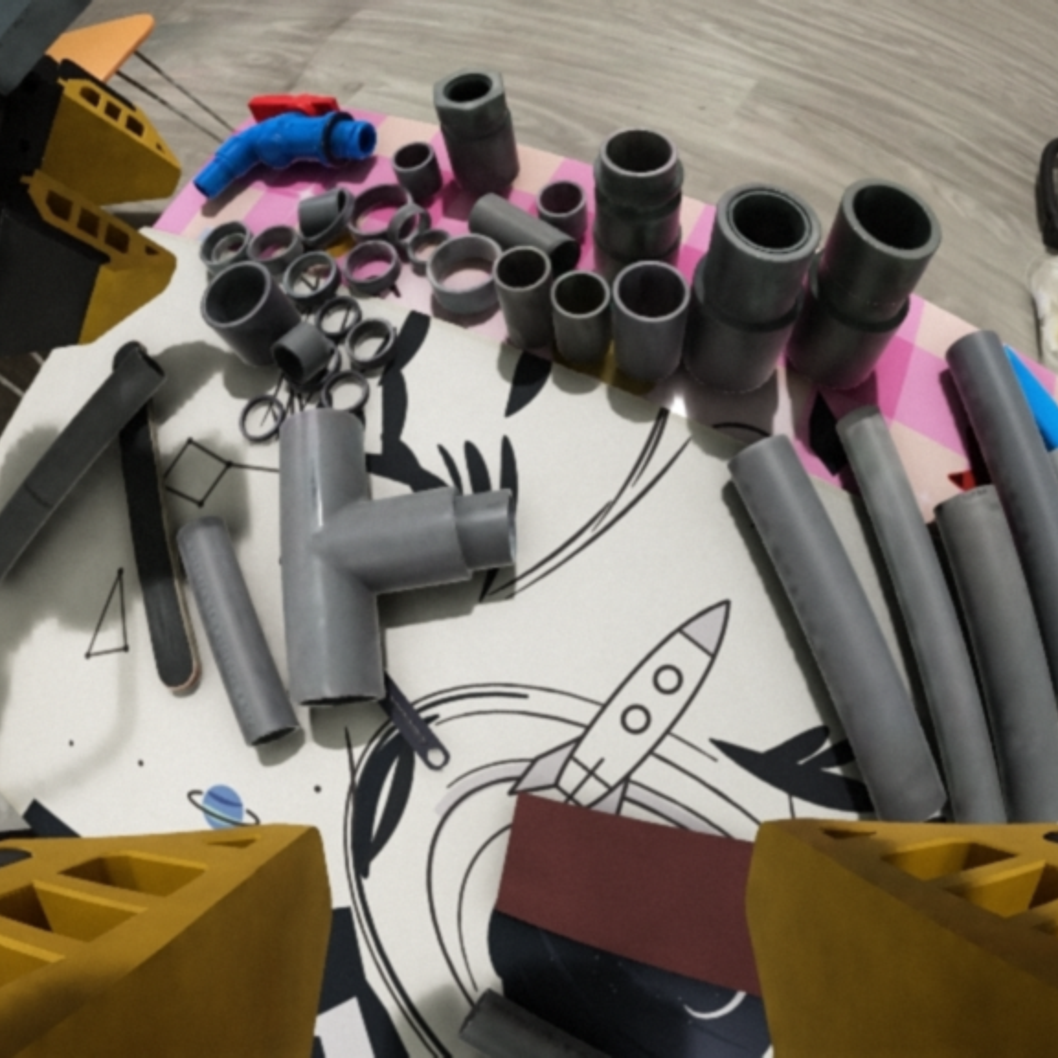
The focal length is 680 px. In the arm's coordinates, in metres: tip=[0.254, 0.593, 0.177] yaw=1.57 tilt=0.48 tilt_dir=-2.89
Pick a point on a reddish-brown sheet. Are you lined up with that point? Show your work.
Reddish-brown sheet: at (592, 869)
Spot straight below the gripper: (584, 766)
Gap right in the image: about 0.003 m
Gap up in the image: about -0.036 m
Image right, in the arm's axes = (cos(yaw), sin(yaw)) = (cos(1.57), sin(1.57)) = (0.001, 1.000)
Image up, in the arm's axes = (-sin(yaw), cos(yaw)) = (-1.000, 0.001)
Move = gap right * image right + gap up * image up = 0.003 * (0.001, 1.000) + (-0.036) * (-1.000, 0.001) = (0.036, 0.003) m
Goal = tip + move = (0.254, 0.593) + (0.036, 0.003) = (0.290, 0.596) m
Length of the move = sqrt(0.036^2 + 0.003^2) = 0.036 m
Lined up (within 0.02 m)? 0.036 >= 0.02, so no
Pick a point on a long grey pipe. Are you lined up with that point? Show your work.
Long grey pipe: at (963, 728)
Spot straight below the gripper: (584, 766)
Gap right in the image: about 0.133 m
Gap up in the image: about 0.004 m
Image right, in the arm's axes = (cos(yaw), sin(yaw)) = (cos(1.57), sin(1.57)) = (0.001, 1.000)
Image up, in the arm's axes = (-sin(yaw), cos(yaw)) = (-1.000, 0.001)
Move = gap right * image right + gap up * image up = 0.133 * (0.001, 1.000) + 0.004 * (-1.000, 0.001) = (-0.004, 0.133) m
Goal = tip + move = (0.254, 0.593) + (-0.004, 0.133) = (0.250, 0.726) m
Length of the move = sqrt((-0.004)^2 + 0.133^2) = 0.133 m
Lined up (within 0.02 m)? 0.133 >= 0.02, so no
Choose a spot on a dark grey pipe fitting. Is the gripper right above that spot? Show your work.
Dark grey pipe fitting: at (759, 294)
Spot straight below the gripper: (584, 766)
Gap right in the image: about 0.062 m
Gap up in the image: about 0.144 m
Image right, in the arm's axes = (cos(yaw), sin(yaw)) = (cos(1.57), sin(1.57)) = (0.001, 1.000)
Image up, in the arm's axes = (-sin(yaw), cos(yaw)) = (-1.000, 0.001)
Move = gap right * image right + gap up * image up = 0.062 * (0.001, 1.000) + 0.144 * (-1.000, 0.001) = (-0.144, 0.062) m
Goal = tip + move = (0.254, 0.593) + (-0.144, 0.062) = (0.110, 0.655) m
Length of the move = sqrt((-0.144)^2 + 0.062^2) = 0.157 m
Lined up (within 0.02 m)? 0.157 >= 0.02, so no
